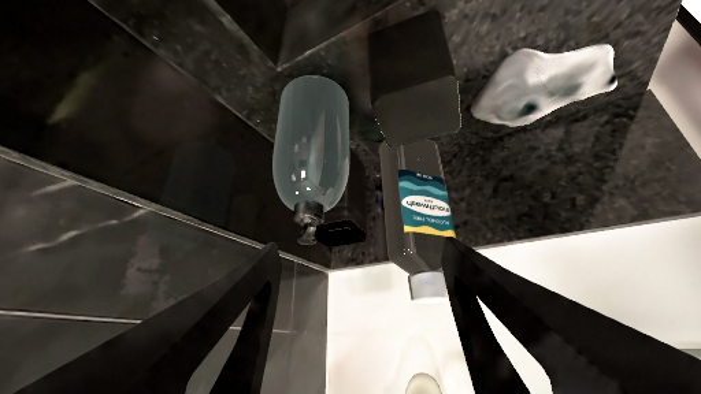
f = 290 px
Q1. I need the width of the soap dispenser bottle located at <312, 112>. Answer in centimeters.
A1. 7 cm

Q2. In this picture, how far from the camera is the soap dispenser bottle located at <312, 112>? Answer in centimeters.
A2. 27 cm

